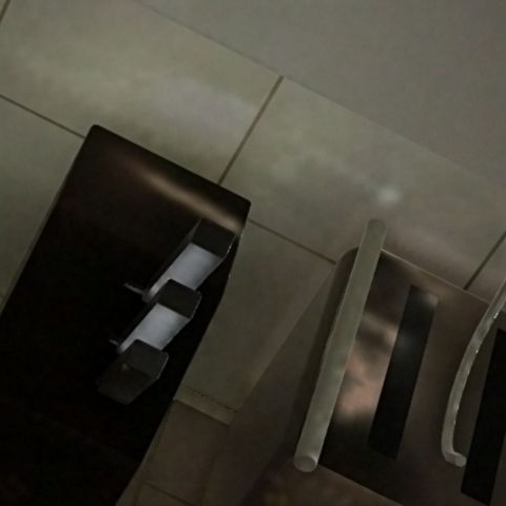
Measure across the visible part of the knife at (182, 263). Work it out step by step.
True span ≈ 2.1 cm
Opposite edges: (172, 251), (200, 283)
Span in the image = √((200 − 172)² + (283 − 251)²) = 43 px
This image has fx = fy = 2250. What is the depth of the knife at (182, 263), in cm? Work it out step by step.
Distance from the camera = focal length × true span / span in the image = 2250 × 2.1 / 43 = 109.9 cm
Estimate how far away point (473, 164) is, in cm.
82.6
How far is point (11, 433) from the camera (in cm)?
117.7
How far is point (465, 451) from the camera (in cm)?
119.5
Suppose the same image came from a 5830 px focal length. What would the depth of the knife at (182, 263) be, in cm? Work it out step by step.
Distance from the camera = focal length × true span / span in the image = 5830 × 2.1 / 43 = 284.7 cm
